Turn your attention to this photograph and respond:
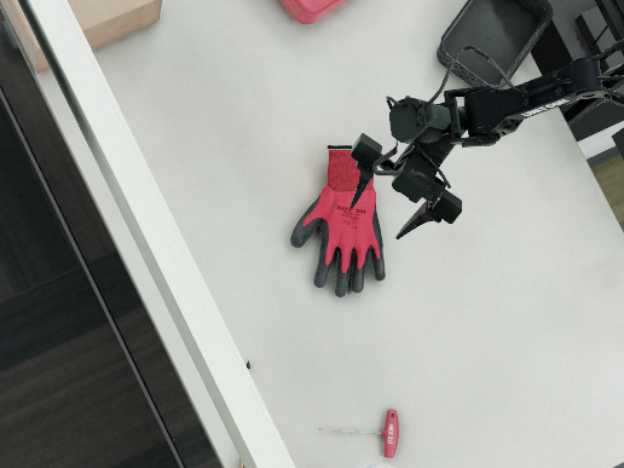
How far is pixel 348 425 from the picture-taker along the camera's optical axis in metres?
2.17

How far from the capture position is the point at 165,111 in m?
2.23

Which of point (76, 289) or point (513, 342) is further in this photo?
point (76, 289)

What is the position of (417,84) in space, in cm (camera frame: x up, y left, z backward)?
(25.9, -18.3, -231.1)

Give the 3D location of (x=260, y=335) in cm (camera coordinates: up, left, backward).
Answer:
(-16.6, 8.4, -217.8)

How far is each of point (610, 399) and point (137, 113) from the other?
92.9 cm

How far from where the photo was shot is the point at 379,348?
220.6 cm

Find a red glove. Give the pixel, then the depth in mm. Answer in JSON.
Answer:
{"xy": [338, 234], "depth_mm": 2202}

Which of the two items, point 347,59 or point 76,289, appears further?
point 76,289

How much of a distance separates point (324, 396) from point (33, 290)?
941 mm

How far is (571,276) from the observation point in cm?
228.7

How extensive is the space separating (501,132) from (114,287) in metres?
1.24

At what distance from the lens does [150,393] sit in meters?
2.77

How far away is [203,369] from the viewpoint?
178.3 cm

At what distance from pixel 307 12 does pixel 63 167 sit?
0.91 m

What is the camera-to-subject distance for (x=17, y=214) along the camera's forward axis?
9.514 ft

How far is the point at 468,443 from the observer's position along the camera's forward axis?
2199 millimetres
